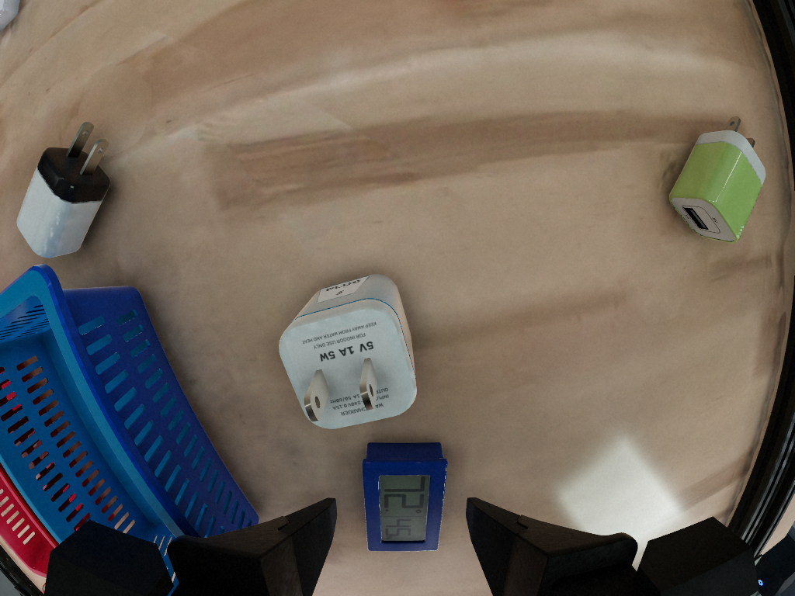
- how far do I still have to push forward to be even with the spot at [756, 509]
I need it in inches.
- 0.3 in
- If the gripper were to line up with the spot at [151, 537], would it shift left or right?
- left
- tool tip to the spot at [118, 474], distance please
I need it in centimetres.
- 16.0 cm
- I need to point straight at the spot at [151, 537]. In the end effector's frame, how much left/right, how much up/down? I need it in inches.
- left: 5.7 in, down: 2.1 in
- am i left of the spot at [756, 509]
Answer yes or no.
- yes
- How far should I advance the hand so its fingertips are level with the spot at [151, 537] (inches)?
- 0.3 in
